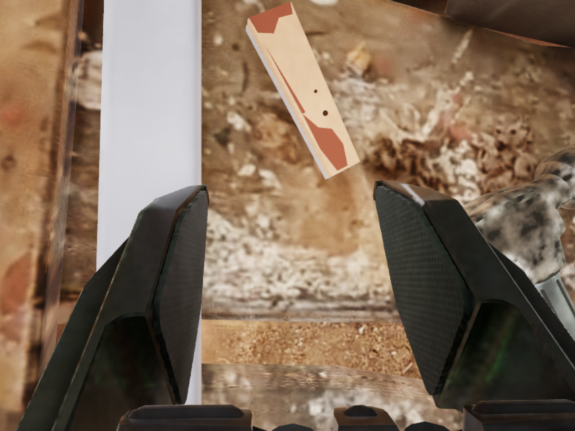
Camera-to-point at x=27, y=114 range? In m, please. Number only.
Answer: 0.146
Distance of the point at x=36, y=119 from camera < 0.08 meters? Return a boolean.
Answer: false
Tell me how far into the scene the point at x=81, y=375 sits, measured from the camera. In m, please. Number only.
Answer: 0.047
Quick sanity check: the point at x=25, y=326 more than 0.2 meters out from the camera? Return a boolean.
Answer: false
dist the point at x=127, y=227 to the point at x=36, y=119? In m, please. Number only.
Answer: 0.055
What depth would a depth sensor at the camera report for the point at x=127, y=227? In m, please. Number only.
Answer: 0.140
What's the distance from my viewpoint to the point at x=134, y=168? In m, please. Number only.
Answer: 0.140
